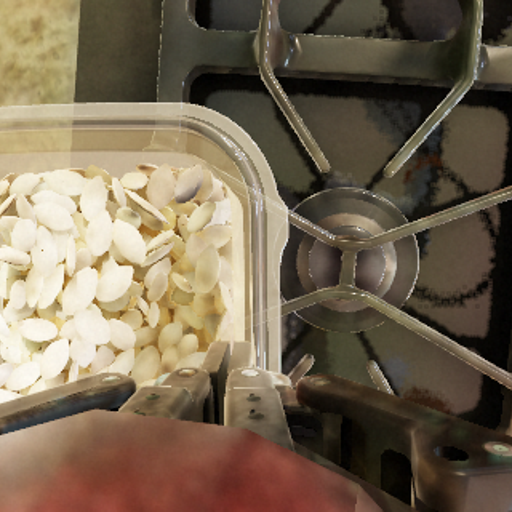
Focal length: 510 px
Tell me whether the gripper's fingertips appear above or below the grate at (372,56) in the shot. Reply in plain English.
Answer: In the shot, the gripper's fingertips are below the grate at (372,56).
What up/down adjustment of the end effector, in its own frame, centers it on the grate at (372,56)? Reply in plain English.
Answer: For the arm to point straight at the grate at (372,56), its up/down shift in the end effector's frame is 0.141 m up.
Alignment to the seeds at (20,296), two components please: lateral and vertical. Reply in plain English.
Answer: In the wrist camera view, aligning the jaws with the seeds at (20,296) takes a move of 0.082 m left and 0.024 m up.
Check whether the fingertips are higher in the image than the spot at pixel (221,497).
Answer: Yes.
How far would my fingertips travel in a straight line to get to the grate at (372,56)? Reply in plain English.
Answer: The gap from the gripper tips to the grate at (372,56) is around 0.189 m.
